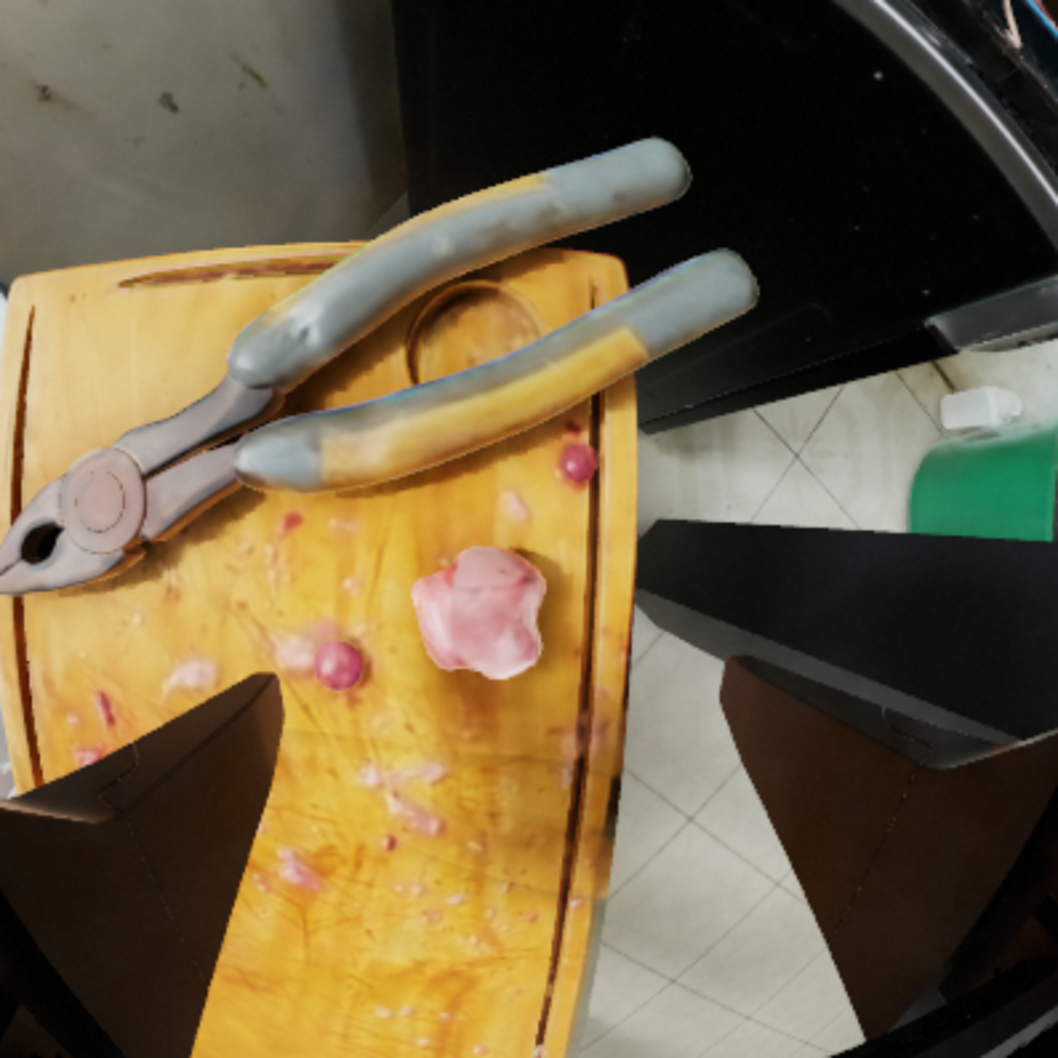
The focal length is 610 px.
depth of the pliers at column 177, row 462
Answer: 13.4 centimeters.
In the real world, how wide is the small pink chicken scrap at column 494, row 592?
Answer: 2.7 centimeters.
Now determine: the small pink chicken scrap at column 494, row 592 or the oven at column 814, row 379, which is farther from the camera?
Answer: The oven.
